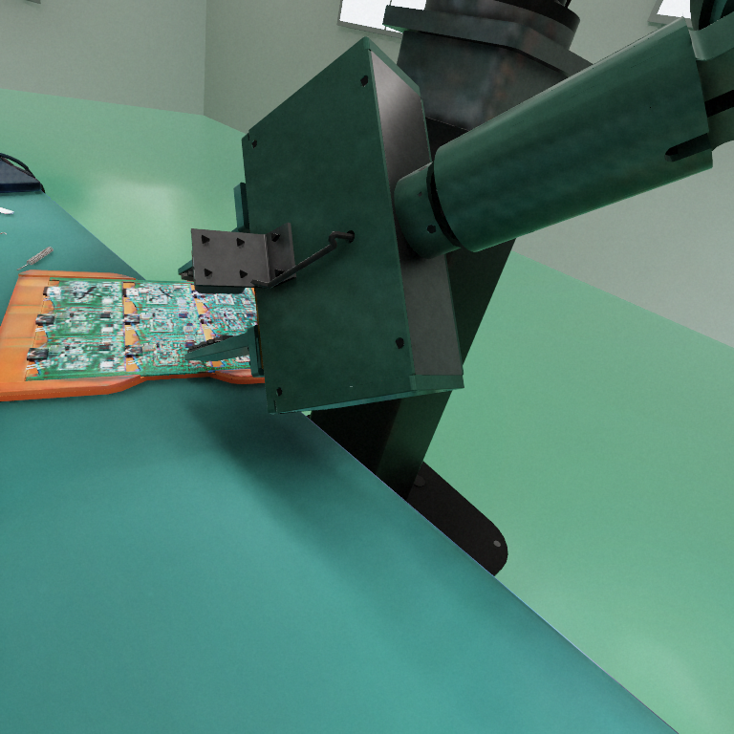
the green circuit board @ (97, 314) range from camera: 37 centimetres.
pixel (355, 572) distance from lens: 24 centimetres.
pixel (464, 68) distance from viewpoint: 36 centimetres.
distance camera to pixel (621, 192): 14 centimetres.
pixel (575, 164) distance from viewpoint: 14 centimetres.
